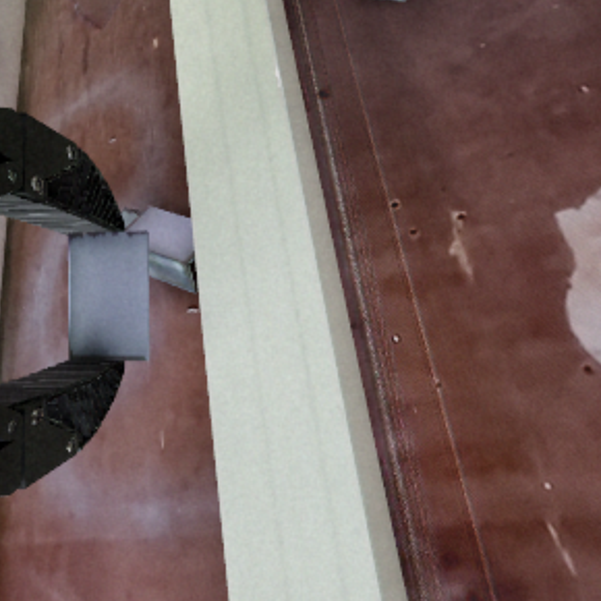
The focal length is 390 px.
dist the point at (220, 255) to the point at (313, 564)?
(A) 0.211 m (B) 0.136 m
B
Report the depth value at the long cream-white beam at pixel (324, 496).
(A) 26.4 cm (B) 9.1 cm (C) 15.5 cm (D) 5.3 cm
C
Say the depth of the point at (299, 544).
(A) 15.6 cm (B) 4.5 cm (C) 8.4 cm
A
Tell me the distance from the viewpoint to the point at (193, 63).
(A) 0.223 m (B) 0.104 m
A
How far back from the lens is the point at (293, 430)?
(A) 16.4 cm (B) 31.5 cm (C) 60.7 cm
A
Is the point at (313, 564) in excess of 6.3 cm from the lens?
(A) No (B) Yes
B
